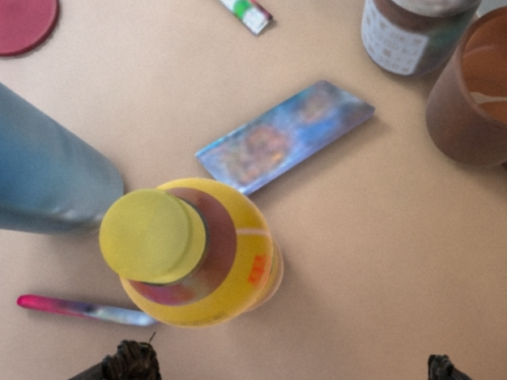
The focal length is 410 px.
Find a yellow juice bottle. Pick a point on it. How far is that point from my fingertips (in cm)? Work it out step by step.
Where the fingertips would meet: at (289, 373), depth ≈ 9.4 cm
Yellow juice bottle: at (243, 267), depth ≈ 16.6 cm
Ahead = object depth − fingertip depth = 16.6 − 9.4 = 7.2 cm
Right of the fingertips ≈ -2.1 cm
Down from the fingertips ≈ -1.4 cm
Straight-line distance = √(ahead² + right² + down²) = √(7.2² + (-2.1)² + (-1.4)²) = 7.6 cm
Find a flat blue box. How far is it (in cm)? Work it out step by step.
Pixel: (291, 120)
Opposite edges: (215, 178), (353, 95)
Size in the image = √((353 − 215)² + (178 − 95)²) = 161 px
True size ≈ 13.4 cm
Depth = focal length × true size / size in the image = 410 × 13.4 / 161 = 34.1 cm
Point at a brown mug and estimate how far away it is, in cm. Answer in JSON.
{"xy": [485, 54], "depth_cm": 32.4}
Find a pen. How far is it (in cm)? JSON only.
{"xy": [62, 307], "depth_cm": 32.0}
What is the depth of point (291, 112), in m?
0.343
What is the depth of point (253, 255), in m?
0.171
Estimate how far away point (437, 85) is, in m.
0.312
